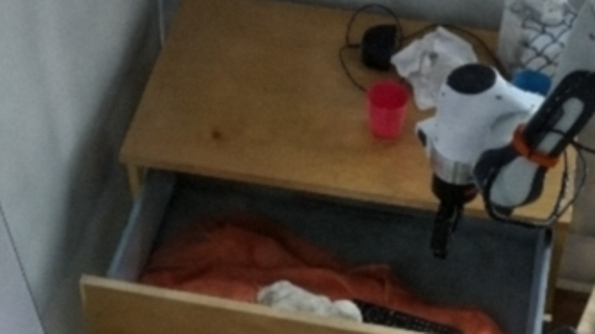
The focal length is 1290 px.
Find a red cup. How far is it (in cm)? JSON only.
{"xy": [393, 98], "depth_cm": 233.9}
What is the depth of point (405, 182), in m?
2.27
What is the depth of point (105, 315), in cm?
221.6
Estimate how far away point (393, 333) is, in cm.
212.1
